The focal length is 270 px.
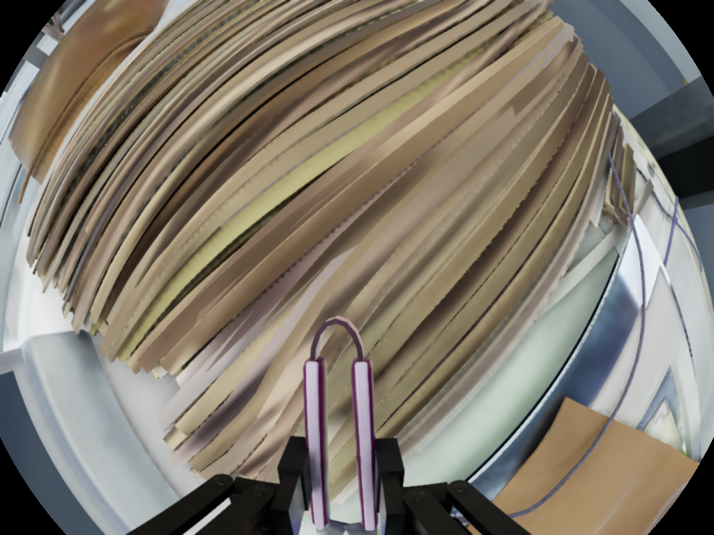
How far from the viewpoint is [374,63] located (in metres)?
0.105

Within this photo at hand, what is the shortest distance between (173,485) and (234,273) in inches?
6.48

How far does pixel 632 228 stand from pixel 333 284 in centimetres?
16.8

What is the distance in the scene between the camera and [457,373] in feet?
0.357

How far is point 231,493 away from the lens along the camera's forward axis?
4.4cm

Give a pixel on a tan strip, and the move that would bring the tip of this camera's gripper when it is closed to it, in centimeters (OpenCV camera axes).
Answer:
[205, 460], offset (-7.5, 3.9, 2.8)

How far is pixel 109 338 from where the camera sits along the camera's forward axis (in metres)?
0.099

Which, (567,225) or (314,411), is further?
(567,225)

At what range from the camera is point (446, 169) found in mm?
103

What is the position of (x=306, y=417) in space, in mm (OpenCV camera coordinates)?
(-14, 42, 67)

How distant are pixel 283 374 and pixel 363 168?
8.8 centimetres

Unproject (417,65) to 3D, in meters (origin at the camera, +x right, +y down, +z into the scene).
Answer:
(0.031, -0.103, 0.110)

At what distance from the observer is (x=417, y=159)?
0.105 metres

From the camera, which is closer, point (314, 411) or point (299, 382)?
point (314, 411)

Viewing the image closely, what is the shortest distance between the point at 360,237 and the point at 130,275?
4.45 inches

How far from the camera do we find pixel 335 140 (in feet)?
0.341

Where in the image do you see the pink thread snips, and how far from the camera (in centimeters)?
(313, 409), 6.7 centimeters

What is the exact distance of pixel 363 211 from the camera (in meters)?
0.103
